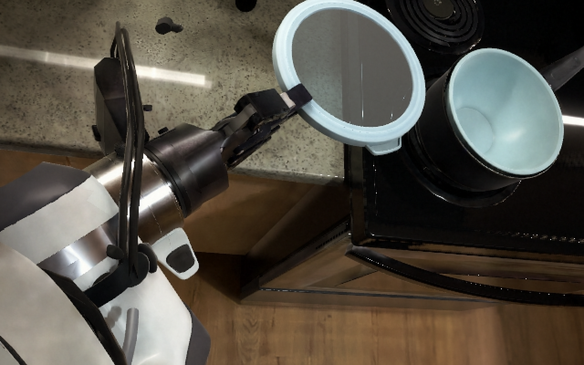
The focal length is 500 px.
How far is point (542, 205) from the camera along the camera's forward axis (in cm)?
77.3

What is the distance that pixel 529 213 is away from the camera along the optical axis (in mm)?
760

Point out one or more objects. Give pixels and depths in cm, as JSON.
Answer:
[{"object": "lid", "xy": [352, 62], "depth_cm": 56.0}]

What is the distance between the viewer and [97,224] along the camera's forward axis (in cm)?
29.8

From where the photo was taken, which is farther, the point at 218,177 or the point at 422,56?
the point at 422,56

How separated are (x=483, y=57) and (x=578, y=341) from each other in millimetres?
1522

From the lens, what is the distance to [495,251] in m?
0.726

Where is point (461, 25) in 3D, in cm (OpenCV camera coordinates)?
(27.9, -25.9, 82.7)

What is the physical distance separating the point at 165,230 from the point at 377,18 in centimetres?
36.2

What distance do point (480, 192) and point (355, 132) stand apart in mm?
332

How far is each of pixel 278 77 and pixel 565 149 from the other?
0.555 meters

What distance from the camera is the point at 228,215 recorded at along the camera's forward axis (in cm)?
106.4

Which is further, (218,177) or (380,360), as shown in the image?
(380,360)

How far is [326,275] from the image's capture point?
3.457 ft

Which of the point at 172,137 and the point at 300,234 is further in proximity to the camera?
the point at 300,234

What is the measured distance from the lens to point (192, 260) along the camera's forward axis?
1.505 ft

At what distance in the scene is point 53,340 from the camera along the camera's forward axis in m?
0.097

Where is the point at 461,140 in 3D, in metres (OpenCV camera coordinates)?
(0.220, -0.054, 0.653)
